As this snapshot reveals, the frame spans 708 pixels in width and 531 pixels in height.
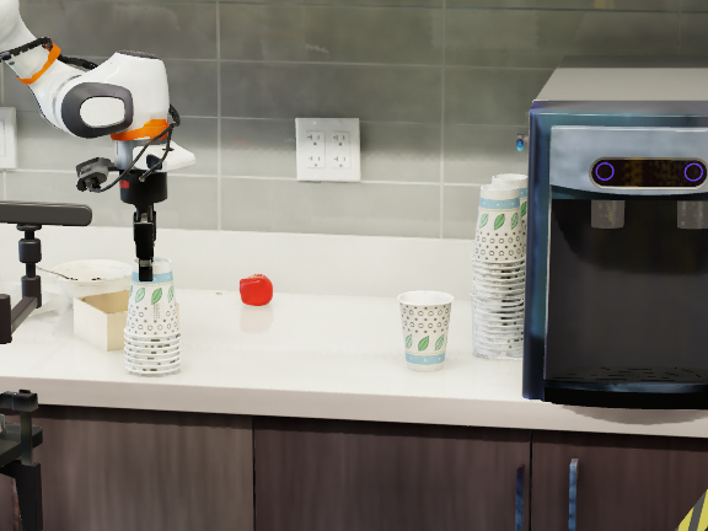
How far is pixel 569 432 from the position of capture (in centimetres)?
345.1

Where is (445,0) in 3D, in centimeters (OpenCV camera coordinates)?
(15.8, -45.6, 393.0)

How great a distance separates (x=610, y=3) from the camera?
3.881 m

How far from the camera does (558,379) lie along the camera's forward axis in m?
3.423

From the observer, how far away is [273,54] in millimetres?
4006

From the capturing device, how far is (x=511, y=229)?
362.0 centimetres

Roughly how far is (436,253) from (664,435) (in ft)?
2.437

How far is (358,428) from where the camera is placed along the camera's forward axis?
351.0 centimetres

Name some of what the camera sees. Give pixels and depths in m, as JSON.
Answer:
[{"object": "clear cup holder", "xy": [508, 309], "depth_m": 3.637}, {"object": "single paper cup", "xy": [425, 343], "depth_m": 3.570}]

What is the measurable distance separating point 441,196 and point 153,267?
2.209ft

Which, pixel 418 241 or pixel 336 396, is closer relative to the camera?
pixel 336 396

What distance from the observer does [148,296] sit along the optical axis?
11.638 ft

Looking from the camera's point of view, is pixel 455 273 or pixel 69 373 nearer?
pixel 69 373

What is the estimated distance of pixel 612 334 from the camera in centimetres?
347.1

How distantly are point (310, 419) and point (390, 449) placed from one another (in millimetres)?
131

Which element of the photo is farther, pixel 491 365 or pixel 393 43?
pixel 393 43

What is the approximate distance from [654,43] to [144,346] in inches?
40.59

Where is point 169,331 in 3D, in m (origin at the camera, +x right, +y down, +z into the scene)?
(-0.289, 0.103, 3.564)
